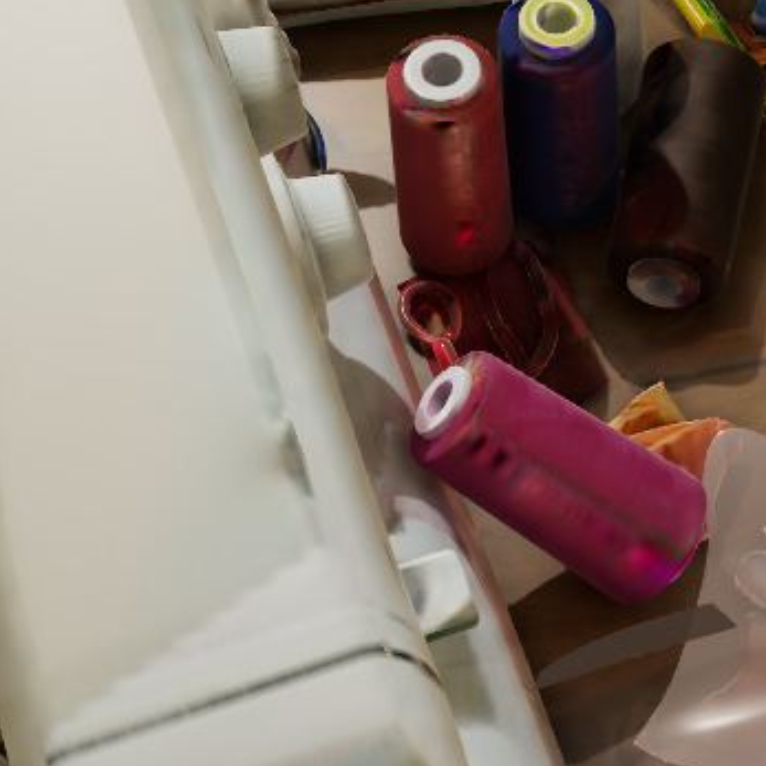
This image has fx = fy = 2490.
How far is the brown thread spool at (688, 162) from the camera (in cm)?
105.7
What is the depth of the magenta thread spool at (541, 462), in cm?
93.4
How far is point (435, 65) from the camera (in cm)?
96.7
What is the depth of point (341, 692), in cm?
65.4
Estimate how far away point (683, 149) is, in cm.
101.2
